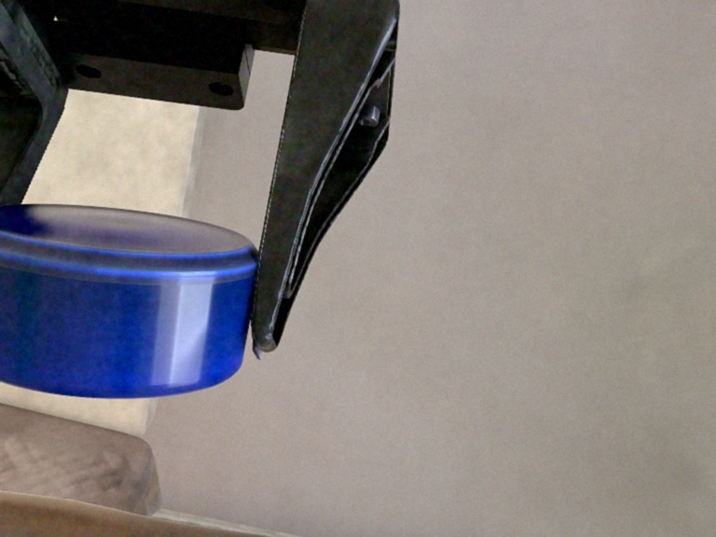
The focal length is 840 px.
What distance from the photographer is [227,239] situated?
18.7cm

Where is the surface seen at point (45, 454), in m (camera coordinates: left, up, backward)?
(0.373, -0.222, -1.001)

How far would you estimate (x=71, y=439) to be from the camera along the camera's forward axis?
3.389 feet

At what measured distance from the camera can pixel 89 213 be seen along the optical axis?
7.59 inches

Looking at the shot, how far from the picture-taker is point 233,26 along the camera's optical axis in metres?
0.212

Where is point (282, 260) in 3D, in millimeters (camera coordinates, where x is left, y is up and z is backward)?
(16, 2, -177)

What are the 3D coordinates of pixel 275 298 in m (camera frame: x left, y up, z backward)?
(0.017, -0.006, -0.178)

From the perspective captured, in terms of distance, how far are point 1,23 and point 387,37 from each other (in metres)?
0.088

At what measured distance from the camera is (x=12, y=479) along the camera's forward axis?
0.955m

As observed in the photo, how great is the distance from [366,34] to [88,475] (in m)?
0.911

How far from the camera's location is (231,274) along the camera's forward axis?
16.8 centimetres

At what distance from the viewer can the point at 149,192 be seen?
103.7 cm

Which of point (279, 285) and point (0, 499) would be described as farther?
point (0, 499)

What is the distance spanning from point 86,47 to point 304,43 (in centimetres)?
7.6

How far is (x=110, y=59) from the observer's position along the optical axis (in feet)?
0.720

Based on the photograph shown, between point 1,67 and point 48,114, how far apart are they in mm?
22

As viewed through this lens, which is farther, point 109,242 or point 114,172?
point 114,172

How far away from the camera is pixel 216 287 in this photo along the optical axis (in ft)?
0.542

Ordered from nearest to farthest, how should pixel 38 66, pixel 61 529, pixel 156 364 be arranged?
pixel 156 364
pixel 38 66
pixel 61 529

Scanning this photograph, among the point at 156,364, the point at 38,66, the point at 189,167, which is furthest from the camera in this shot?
the point at 189,167

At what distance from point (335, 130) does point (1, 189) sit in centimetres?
8.7

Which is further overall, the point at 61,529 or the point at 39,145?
the point at 61,529
